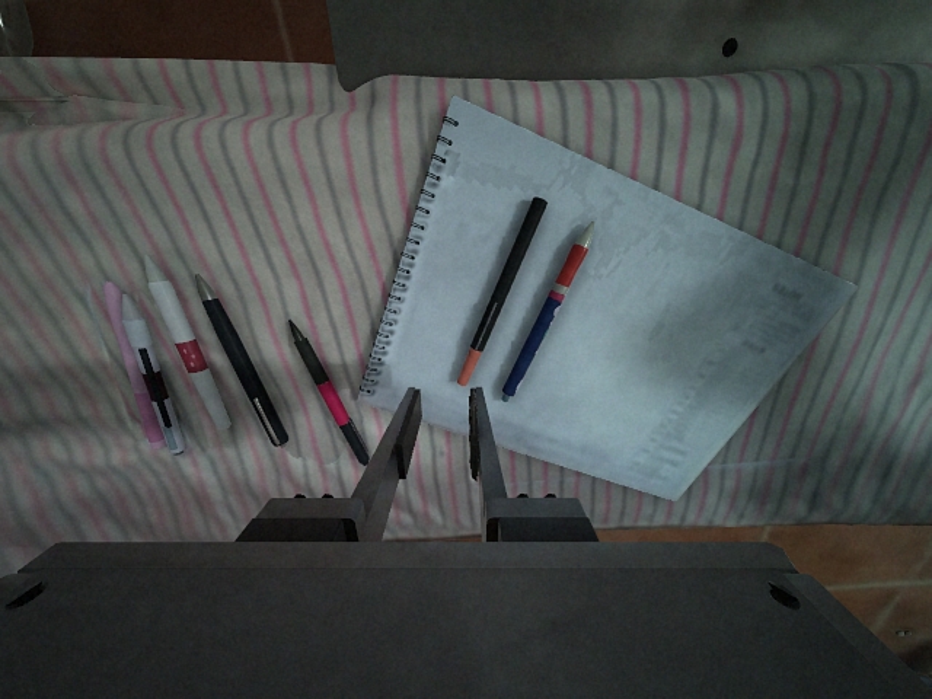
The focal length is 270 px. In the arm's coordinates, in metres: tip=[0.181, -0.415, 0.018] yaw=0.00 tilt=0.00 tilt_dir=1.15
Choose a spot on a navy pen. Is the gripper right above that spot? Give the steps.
Navy pen: at (561, 293)
Spot straight below the gripper: (450, 365)
Error right in the image ≈ 0.075 m
Error up in the image ≈ 0.057 m
Image right, in the arm's axes = (cos(yaw), sin(yaw)) = (cos(0.00), sin(0.00)) = (1.000, 0.000)
Image up, in the arm's axes = (-sin(yaw), cos(yaw)) = (0.000, 1.000)
Move = error right · image right + error up · image up = 0.075 · (1.000, 0.000) + 0.057 · (0.000, 1.000) = (0.075, 0.057) m
New position = tip + move = (0.181, -0.415) + (0.075, 0.057) = (0.256, -0.358) m
Distance to move = √(0.075² + 0.057²) = 0.094 m
Lined up (within 0.02 m)? 0.094 ≥ 0.02, so no
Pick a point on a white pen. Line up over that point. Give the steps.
White pen: at (166, 409)
Spot straight below the gripper: (450, 365)
Error right in the image ≈ -0.230 m
Error up in the image ≈ -0.039 m
Image right, in the arm's axes = (cos(yaw), sin(yaw)) = (cos(0.00), sin(0.00)) = (1.000, 0.000)
Image up, in the arm's axes = (-sin(yaw), cos(yaw)) = (0.000, 1.000)
Move = error right · image right + error up · image up = -0.230 · (1.000, 0.000) + (-0.039) · (0.000, 1.000) = (-0.230, -0.039) m
New position = tip + move = (0.181, -0.415) + (-0.230, -0.039) = (-0.049, -0.454) m
Distance to move = √((-0.230)² + (-0.039)²) = 0.233 m
Already lined up (within 0.02 m)? 0.233 ≥ 0.02, so no
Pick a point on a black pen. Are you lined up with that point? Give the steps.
Black pen: at (236, 354)
Spot straight below the gripper: (450, 365)
Error right in the image ≈ -0.157 m
Error up in the image ≈ 0.010 m
Image right, in the arm's axes = (cos(yaw), sin(yaw)) = (cos(0.00), sin(0.00)) = (1.000, 0.000)
Image up, in the arm's axes = (-sin(yaw), cos(yaw)) = (0.000, 1.000)
Move = error right · image right + error up · image up = -0.157 · (1.000, 0.000) + 0.010 · (0.000, 1.000) = (-0.157, 0.010) m
New position = tip + move = (0.181, -0.415) + (-0.157, 0.010) = (0.024, -0.405) m
Distance to move = √((-0.157)² + 0.010²) = 0.157 m
Lined up (within 0.02 m)? 0.157 ≥ 0.02, so no
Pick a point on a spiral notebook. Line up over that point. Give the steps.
Spiral notebook: at (744, 306)
Spot straight below the gripper: (450, 365)
Error right in the image ≈ 0.210 m
Error up in the image ≈ 0.046 m
Image right, in the arm's axes = (cos(yaw), sin(yaw)) = (cos(0.00), sin(0.00)) = (1.000, 0.000)
Image up, in the arm's axes = (-sin(yaw), cos(yaw)) = (0.000, 1.000)
Move = error right · image right + error up · image up = 0.210 · (1.000, 0.000) + 0.046 · (0.000, 1.000) = (0.210, 0.046) m
New position = tip + move = (0.181, -0.415) + (0.210, 0.046) = (0.391, -0.369) m
Distance to move = √(0.210² + 0.046²) = 0.215 m
Already lined up (within 0.02 m)? 0.215 ≥ 0.02, so no
